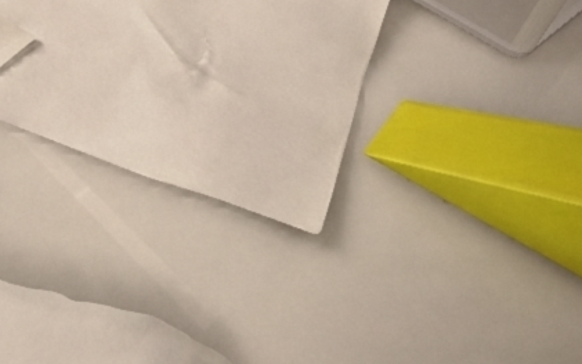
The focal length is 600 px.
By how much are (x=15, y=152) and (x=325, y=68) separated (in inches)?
4.01

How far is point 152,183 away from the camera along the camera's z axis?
6.28 inches

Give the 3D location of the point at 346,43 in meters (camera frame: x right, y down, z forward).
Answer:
(0.017, -0.047, 0.207)

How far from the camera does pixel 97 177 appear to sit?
15.6 cm

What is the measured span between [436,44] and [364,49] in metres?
0.029

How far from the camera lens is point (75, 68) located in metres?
0.176

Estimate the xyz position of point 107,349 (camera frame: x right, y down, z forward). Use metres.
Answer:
(-0.032, 0.029, 0.103)

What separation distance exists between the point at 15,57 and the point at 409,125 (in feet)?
0.401

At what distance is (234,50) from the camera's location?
19.7 centimetres

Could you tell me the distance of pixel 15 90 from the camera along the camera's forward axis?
0.165 meters

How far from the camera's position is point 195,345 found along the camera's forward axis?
11.3cm

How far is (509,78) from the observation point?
0.714ft

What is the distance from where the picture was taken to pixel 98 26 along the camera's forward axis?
7.52 inches

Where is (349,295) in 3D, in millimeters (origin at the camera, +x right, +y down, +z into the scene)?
(12, 26, 154)

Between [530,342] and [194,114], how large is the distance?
9.9cm

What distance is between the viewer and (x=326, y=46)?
8.09 inches
